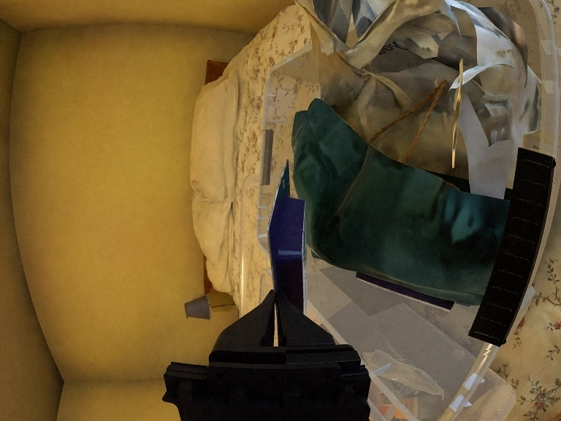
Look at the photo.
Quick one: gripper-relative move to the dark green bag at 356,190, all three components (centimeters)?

Right: 6.7 cm, up: 7.5 cm, forward: 4.9 cm.

